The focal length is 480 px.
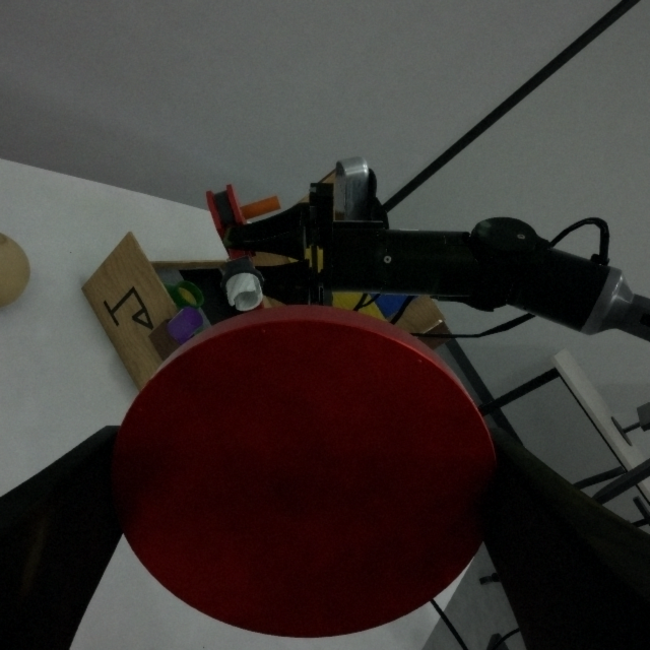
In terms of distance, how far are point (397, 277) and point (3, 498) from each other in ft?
1.110

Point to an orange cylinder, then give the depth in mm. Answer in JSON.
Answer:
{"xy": [273, 201], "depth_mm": 450}

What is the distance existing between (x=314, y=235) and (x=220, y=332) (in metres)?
0.303

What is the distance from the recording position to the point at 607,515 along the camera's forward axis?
85 millimetres

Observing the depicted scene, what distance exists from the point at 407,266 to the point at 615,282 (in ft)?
0.509

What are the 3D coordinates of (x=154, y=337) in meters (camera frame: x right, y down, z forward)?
(-0.145, 0.011, 0.407)

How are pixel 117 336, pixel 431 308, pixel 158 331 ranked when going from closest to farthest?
pixel 158 331, pixel 117 336, pixel 431 308

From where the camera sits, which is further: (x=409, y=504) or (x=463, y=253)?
(x=463, y=253)

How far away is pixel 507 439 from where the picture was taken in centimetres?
11.3

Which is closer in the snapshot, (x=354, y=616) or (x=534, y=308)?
(x=354, y=616)

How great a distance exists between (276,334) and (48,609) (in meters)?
0.065

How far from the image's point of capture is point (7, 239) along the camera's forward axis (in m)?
0.387

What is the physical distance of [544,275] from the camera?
1.232 ft

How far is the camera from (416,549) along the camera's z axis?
114mm

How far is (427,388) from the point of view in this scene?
99mm

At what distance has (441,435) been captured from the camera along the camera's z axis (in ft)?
0.339

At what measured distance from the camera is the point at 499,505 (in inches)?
4.21

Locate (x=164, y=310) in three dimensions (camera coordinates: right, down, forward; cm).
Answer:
(-14.4, -1.3, 42.7)

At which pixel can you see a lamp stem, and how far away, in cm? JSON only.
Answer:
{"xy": [242, 287], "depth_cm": 35.7}
